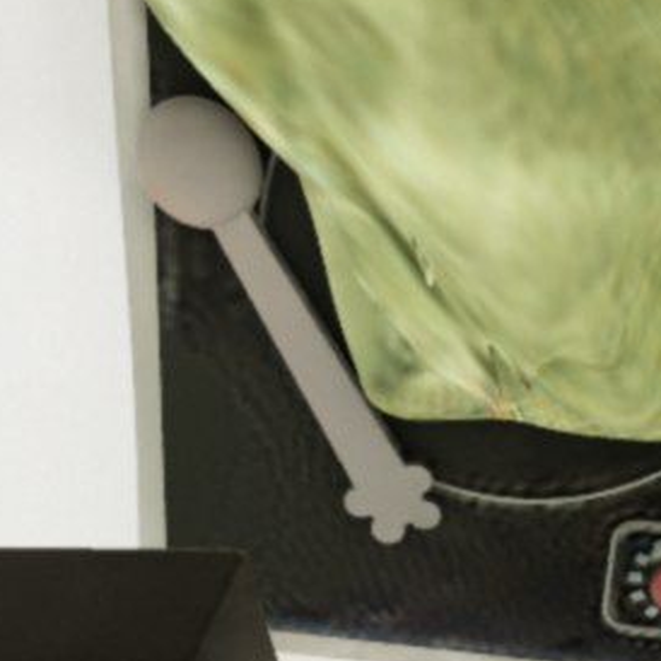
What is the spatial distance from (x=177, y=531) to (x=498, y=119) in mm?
124

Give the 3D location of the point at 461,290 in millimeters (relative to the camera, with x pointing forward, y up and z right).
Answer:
(163, 8, 24)

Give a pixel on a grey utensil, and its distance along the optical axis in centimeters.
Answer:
(201, 153), 17.3 centimeters

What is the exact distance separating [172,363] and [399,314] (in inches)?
2.23

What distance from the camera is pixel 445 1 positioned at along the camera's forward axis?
141mm

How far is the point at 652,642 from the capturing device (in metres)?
0.203

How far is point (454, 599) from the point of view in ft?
0.687

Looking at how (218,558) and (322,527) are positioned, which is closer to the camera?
(218,558)

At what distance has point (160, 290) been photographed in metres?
0.194

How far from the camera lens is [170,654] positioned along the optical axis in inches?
1.86

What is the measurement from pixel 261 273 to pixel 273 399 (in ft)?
0.099

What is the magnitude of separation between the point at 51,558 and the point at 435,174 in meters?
0.112

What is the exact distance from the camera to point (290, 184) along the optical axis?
17.8 cm

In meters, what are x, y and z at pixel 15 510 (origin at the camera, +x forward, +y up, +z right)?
(0.230, -0.041, -0.072)

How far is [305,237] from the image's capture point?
18.2 centimetres

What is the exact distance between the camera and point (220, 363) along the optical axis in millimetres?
198
